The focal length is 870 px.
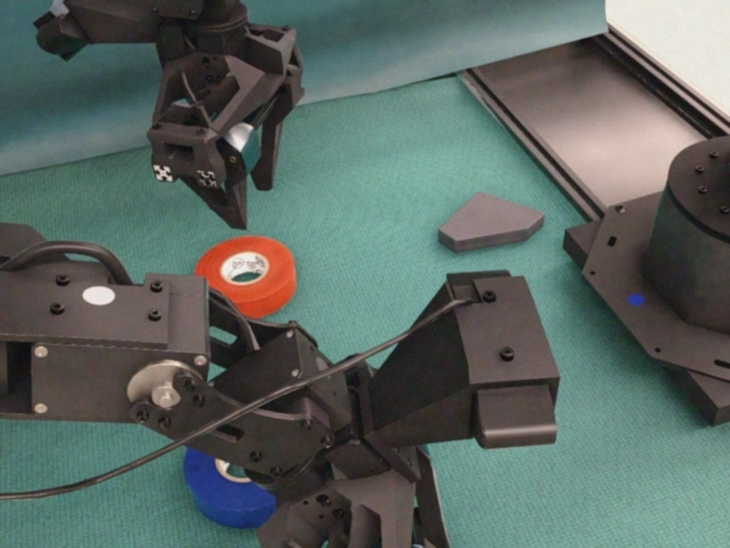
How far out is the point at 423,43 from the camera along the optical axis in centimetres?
85.3

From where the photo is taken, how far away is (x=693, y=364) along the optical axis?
0.54 metres

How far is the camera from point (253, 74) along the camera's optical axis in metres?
0.54

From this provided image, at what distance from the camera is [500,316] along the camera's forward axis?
33.2cm

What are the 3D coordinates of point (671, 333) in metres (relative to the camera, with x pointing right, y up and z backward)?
(0.197, -0.038, -0.560)

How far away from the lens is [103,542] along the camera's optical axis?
50.2 cm

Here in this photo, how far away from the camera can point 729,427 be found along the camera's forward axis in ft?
1.78

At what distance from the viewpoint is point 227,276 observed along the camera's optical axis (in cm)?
66.4

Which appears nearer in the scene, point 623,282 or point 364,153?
point 623,282

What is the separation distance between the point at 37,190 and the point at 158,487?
35.1 cm

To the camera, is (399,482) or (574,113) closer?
(399,482)

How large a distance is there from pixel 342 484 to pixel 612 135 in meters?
0.55

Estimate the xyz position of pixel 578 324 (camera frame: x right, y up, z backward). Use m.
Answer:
(0.152, -0.036, -0.619)

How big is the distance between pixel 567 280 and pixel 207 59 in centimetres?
30.7

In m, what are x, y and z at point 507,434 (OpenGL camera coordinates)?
(0.049, -0.056, -0.301)

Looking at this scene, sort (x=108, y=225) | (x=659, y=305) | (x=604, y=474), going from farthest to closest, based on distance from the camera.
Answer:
(x=108, y=225)
(x=659, y=305)
(x=604, y=474)

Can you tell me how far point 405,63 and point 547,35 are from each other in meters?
0.15

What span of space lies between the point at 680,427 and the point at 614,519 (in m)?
0.09

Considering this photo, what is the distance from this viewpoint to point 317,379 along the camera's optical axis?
30.4cm

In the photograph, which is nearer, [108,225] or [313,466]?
[313,466]

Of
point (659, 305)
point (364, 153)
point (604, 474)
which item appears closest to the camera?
point (604, 474)

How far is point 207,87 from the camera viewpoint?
21.66 inches

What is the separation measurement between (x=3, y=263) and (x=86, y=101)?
1.650 ft
